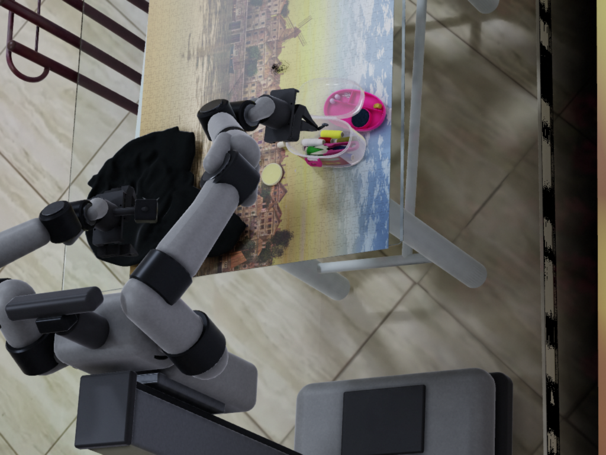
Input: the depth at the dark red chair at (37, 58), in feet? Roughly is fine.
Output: 14 ft, roughly.
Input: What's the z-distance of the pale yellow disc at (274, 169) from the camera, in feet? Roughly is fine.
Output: The depth is 13 ft.
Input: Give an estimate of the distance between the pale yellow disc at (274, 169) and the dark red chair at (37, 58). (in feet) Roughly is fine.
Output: Approximately 2 ft.
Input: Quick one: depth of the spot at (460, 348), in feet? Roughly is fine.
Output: Close to 14 ft.
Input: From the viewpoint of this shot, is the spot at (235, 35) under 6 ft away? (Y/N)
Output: N
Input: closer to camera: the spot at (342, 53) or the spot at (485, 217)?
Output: The spot at (342, 53) is nearer.
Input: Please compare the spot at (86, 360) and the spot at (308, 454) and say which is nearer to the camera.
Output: Should be the spot at (86, 360).
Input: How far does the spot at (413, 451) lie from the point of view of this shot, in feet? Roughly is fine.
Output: It's roughly 14 ft from the lens.
